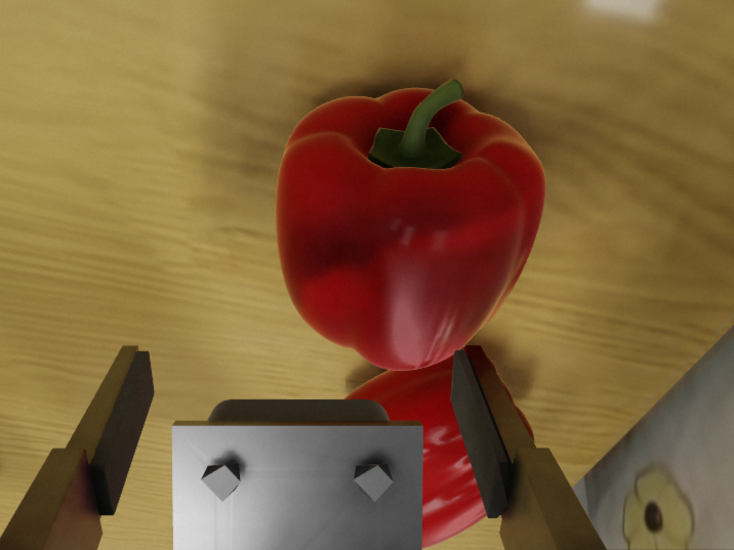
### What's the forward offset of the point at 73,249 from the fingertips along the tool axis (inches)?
approx. 4.2 inches

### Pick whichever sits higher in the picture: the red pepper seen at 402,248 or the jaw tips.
the red pepper seen at 402,248

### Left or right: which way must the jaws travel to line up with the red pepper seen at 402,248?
right

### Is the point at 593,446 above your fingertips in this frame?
no

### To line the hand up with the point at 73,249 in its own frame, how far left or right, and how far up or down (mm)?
left: 97 millimetres; down: 14 millimetres

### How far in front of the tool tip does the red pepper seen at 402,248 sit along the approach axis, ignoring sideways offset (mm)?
approx. 6 millimetres

